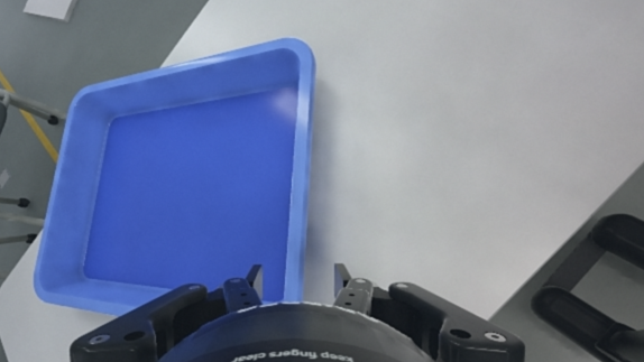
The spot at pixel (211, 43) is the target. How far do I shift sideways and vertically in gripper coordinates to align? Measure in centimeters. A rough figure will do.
Left 12 centimeters, up 25 centimeters
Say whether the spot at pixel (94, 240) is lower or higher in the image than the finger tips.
Higher
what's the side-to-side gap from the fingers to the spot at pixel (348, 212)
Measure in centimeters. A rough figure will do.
Right 5 centimeters
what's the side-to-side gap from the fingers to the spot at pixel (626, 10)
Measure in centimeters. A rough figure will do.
Right 26 centimeters
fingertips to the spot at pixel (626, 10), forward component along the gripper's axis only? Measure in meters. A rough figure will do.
0.06 meters
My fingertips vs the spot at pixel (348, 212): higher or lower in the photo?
Lower
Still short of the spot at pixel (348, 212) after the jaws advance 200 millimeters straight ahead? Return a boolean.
False
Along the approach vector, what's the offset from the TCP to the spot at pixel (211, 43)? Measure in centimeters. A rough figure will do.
23 centimeters
